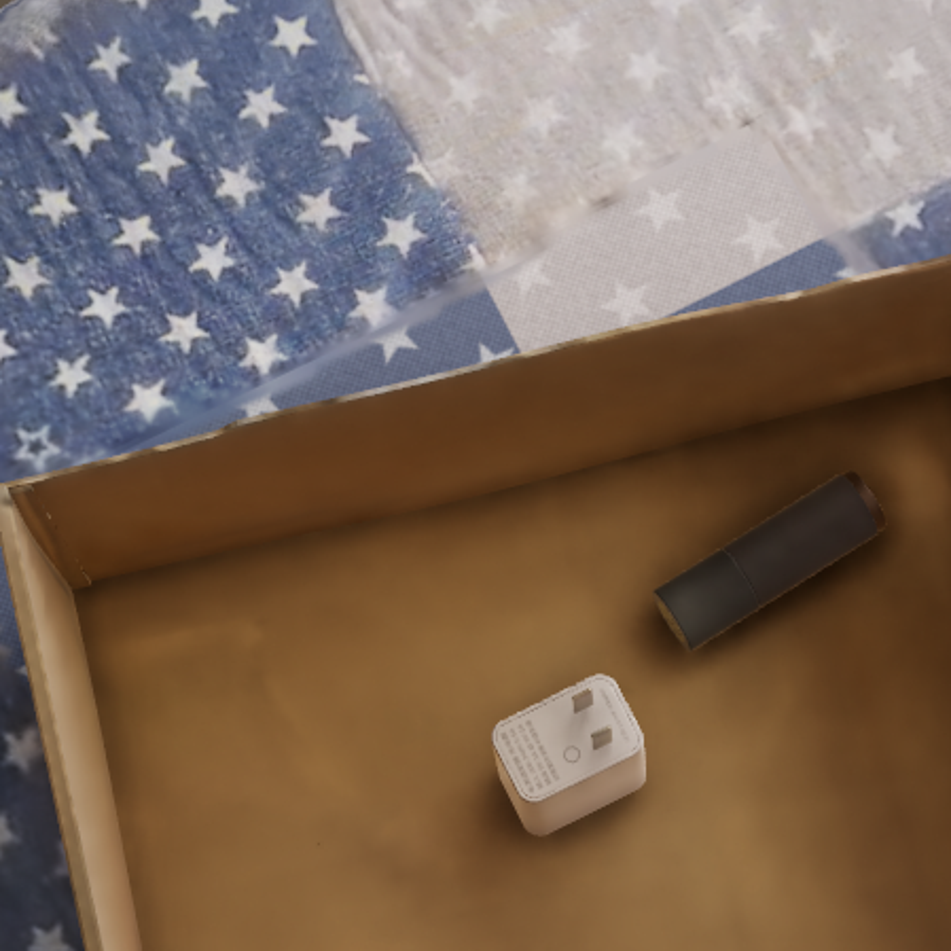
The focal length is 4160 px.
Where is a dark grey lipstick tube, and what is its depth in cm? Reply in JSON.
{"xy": [797, 543], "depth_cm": 125.3}
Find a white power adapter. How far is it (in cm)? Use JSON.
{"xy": [545, 761], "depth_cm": 120.9}
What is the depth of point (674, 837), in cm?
124.8
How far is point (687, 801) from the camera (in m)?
1.252
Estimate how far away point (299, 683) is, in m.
1.264
